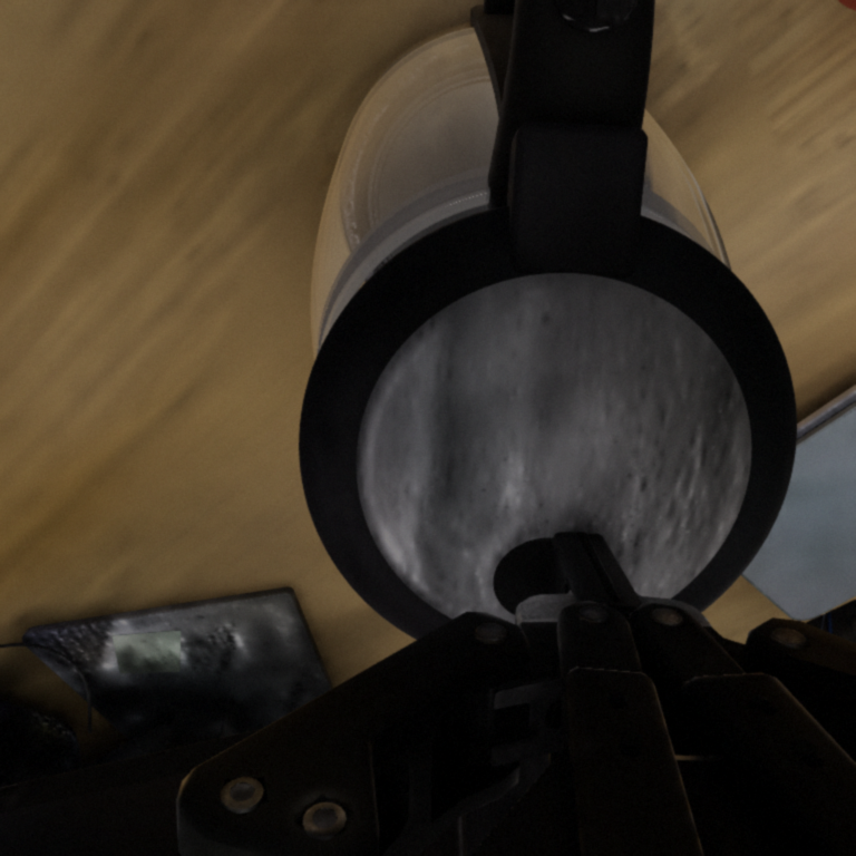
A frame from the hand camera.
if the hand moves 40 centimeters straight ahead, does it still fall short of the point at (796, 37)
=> No.
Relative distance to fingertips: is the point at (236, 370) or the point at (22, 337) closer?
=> The point at (236, 370).
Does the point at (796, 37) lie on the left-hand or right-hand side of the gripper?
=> Right.
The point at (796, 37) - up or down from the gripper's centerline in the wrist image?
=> Up.
